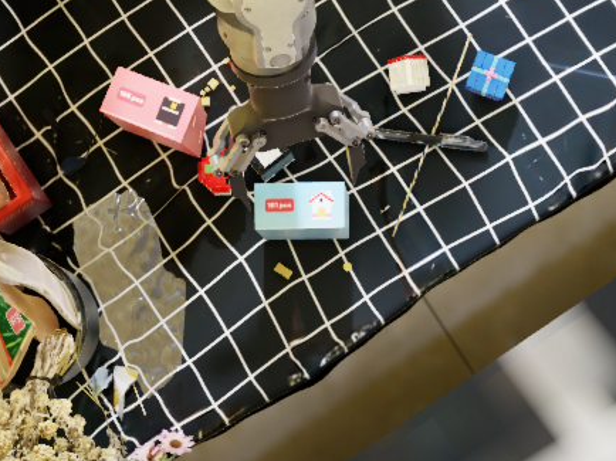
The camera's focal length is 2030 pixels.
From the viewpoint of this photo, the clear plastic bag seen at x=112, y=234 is 1.84 m away.
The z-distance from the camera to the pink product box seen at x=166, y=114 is 1.77 m.
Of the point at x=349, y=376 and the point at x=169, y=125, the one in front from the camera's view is the point at x=169, y=125.
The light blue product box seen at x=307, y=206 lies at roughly 1.75 m from the camera.
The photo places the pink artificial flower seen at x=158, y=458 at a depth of 1.81 m.
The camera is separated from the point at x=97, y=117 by 1.88 m.
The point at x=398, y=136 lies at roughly 1.85 m from the camera.
